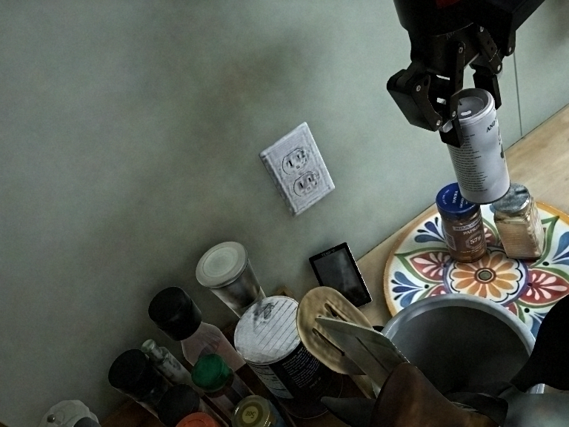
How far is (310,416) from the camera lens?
0.649m

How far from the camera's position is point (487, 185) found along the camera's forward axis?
0.529 metres

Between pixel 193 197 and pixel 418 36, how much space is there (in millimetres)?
319

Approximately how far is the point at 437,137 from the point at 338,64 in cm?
21.9

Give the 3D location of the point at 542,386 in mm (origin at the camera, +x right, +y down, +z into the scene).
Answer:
(202, 135, 420)

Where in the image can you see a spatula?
(375, 354)

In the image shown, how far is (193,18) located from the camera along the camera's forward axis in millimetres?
525

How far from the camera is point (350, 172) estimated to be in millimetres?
721

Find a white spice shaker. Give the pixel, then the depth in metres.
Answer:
[483,159], 0.508 metres

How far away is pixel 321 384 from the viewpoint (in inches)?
24.42

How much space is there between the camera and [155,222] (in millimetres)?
617

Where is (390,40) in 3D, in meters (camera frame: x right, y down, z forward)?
(0.127, -0.209, 0.648)

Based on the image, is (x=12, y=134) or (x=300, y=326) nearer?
(x=300, y=326)

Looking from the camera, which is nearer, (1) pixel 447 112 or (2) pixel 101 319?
(1) pixel 447 112

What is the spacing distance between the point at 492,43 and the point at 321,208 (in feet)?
1.098

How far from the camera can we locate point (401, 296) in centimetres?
71.6

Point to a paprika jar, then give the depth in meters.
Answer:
(465, 224), 0.668 meters

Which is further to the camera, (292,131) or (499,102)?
(292,131)

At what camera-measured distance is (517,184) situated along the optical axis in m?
0.644

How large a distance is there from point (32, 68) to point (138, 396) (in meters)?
0.390
